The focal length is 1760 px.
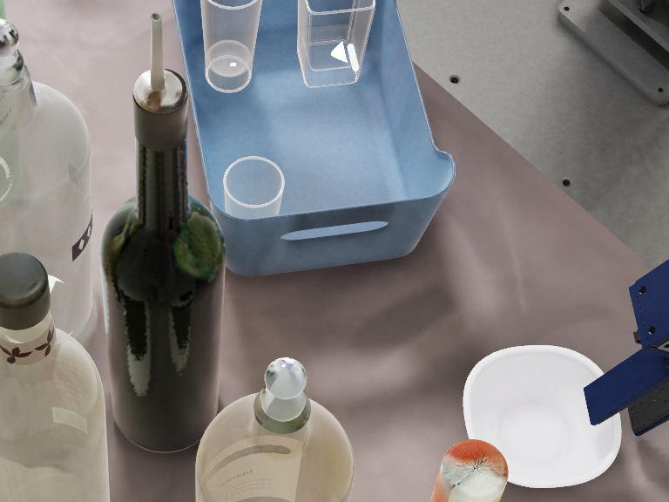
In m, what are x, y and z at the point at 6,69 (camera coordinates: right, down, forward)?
(-0.177, -0.098, 0.949)

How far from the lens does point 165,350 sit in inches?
39.94

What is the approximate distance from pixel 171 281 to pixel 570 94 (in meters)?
1.098

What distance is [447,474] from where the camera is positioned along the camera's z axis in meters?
0.803

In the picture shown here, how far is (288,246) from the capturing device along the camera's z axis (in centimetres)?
116.3

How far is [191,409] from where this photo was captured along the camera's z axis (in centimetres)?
109.1

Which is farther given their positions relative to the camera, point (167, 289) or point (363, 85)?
point (363, 85)

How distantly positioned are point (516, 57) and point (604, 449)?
0.931 m

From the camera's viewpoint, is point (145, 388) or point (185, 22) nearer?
point (145, 388)

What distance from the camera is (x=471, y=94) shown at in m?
1.969

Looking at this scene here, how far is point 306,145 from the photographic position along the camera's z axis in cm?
127.2

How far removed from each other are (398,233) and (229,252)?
0.373 ft

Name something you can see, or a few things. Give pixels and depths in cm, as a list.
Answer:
- clear glass (220,23): 121.5 cm
- green wine bottle (182,360): 102.9 cm

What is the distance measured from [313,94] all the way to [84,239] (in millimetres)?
276

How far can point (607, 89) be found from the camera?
6.520 ft

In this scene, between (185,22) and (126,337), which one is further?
(185,22)

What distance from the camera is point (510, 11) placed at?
2.036 meters

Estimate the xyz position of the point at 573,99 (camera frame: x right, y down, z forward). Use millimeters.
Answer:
(268, -169, 1976)
